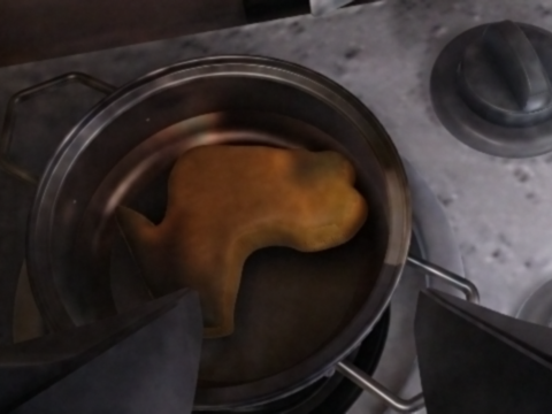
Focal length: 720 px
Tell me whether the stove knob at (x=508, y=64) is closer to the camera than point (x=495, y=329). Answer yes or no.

no

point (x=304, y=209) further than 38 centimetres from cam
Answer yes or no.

no

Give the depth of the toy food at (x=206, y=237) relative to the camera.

It's roughly 19.1 centimetres from the lens.

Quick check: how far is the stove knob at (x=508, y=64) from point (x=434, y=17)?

Around 4.4 centimetres.

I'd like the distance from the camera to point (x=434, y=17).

I'd estimate 26.1 centimetres.

